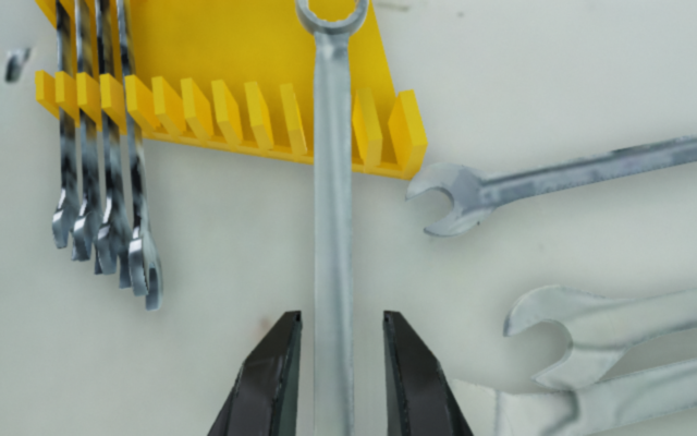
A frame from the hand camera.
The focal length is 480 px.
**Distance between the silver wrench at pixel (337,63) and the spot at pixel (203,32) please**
approximately 2.4 inches

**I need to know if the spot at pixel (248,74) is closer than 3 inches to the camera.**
nope

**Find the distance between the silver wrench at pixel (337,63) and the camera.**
approximately 4.6 inches

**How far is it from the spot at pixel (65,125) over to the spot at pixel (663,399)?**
approximately 6.7 inches

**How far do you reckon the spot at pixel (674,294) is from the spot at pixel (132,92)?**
approximately 6.0 inches

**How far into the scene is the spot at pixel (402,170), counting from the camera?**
approximately 5.3 inches

